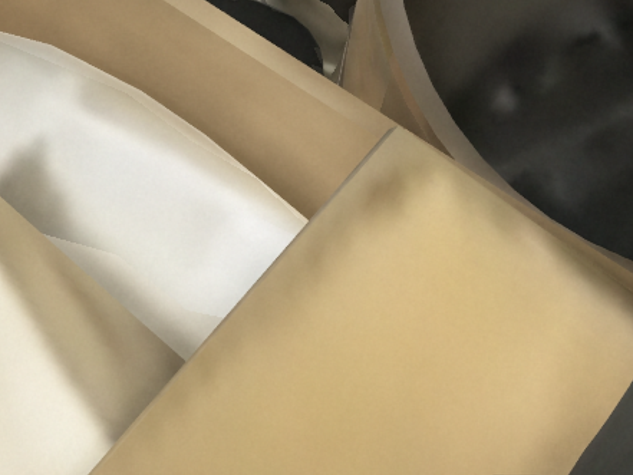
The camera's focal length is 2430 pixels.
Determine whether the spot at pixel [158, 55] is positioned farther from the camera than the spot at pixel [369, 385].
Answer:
yes
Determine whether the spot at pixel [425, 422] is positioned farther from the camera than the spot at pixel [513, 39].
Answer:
no
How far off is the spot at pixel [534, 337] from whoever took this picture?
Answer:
0.364 m
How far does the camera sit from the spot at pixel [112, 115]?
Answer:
0.396 m
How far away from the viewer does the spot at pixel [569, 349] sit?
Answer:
0.366 m
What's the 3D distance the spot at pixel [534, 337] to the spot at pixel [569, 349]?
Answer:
0.006 m
